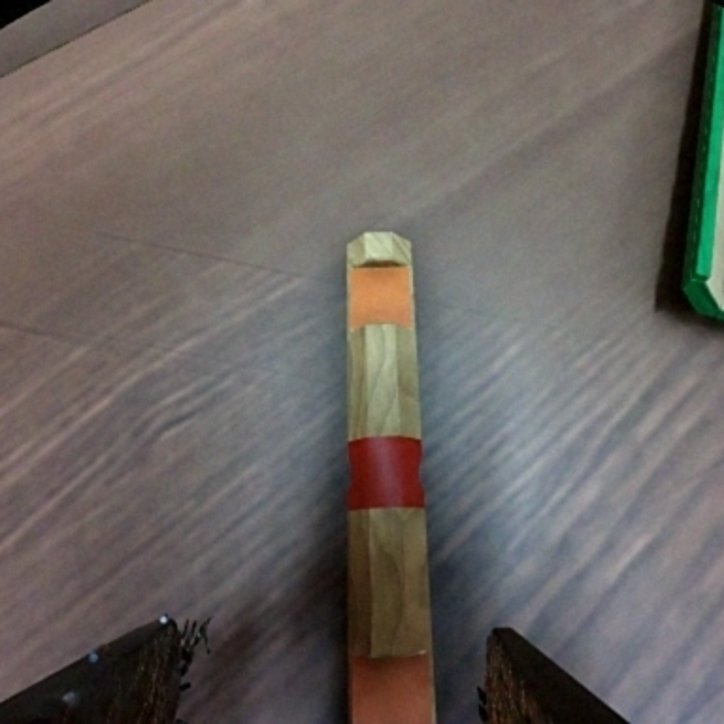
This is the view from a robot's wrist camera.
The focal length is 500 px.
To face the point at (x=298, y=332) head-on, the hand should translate 21 millimeters left and 50 millimeters up.
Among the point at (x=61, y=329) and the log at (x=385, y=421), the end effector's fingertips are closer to the log at (x=385, y=421).
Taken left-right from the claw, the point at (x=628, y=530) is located 76 millimeters right.
